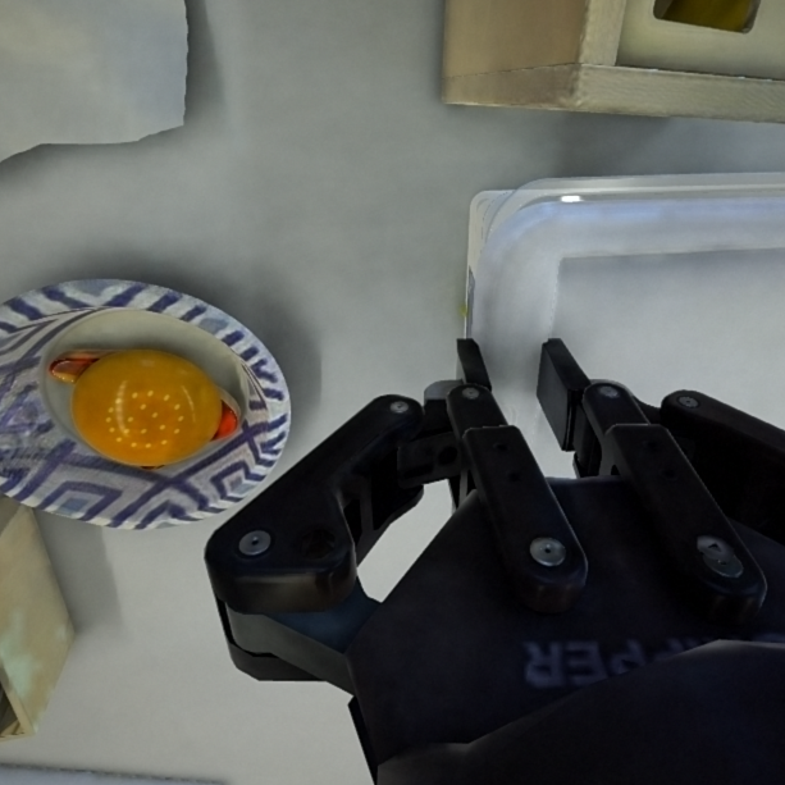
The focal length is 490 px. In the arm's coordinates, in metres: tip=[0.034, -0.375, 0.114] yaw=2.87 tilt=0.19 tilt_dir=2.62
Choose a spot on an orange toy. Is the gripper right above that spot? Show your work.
Orange toy: pixel (173, 425)
Spot straight below the gripper: (489, 340)
Offset right in the picture ~ -0.142 m
Offset up in the picture ~ -0.076 m
Picture right, in the arm's axes = (cos(yaw), sin(yaw)) = (cos(2.87), sin(2.87)) = (-0.963, 0.268)
Picture up, in the arm's axes = (-sin(yaw), cos(yaw)) = (-0.268, -0.963)
Move = offset right * picture right + offset up * picture up = -0.142 * (-0.963, 0.268) + (-0.076) * (-0.268, -0.963) = (0.157, 0.035) m
Goal = tip + move = (0.034, -0.375) + (0.157, 0.035) = (0.191, -0.340) m
Distance to move = sqrt(0.157**2 + 0.035**2) = 0.161 m
Lined up (within 0.02 m)? 0.161 >= 0.02, so no
